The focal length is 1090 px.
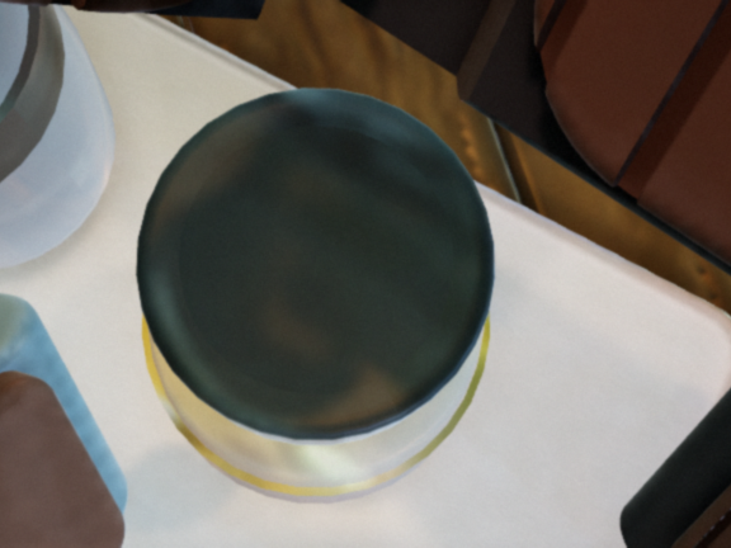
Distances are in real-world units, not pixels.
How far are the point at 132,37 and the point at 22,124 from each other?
59 millimetres

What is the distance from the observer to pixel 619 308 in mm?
188

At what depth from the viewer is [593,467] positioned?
0.182m

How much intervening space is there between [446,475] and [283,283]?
9.2cm

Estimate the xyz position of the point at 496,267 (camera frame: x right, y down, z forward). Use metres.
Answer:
(0.023, -0.001, 0.188)

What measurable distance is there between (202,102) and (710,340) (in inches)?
3.82

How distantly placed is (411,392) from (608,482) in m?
0.096

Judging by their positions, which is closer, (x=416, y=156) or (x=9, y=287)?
(x=416, y=156)

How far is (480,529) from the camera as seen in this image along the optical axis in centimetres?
17.9

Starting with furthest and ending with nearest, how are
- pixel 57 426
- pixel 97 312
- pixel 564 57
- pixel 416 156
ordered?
1. pixel 97 312
2. pixel 416 156
3. pixel 57 426
4. pixel 564 57

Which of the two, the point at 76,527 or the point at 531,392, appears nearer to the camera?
the point at 76,527

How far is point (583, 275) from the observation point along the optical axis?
7.42 inches

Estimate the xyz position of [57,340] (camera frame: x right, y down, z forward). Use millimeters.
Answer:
(-52, 11, 183)

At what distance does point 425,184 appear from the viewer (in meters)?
0.100

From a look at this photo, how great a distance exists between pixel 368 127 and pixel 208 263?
0.063 feet

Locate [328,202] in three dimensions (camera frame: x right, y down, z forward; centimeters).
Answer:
(-0.3, -0.7, 9.9)

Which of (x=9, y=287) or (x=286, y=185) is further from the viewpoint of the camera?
(x=9, y=287)

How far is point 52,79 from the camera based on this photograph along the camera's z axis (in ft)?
0.471

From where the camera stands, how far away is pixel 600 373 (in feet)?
0.608

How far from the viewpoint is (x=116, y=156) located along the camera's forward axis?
0.189 m

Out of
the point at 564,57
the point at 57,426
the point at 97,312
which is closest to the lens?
the point at 564,57

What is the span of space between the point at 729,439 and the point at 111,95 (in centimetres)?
13.4

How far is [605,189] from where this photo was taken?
33mm
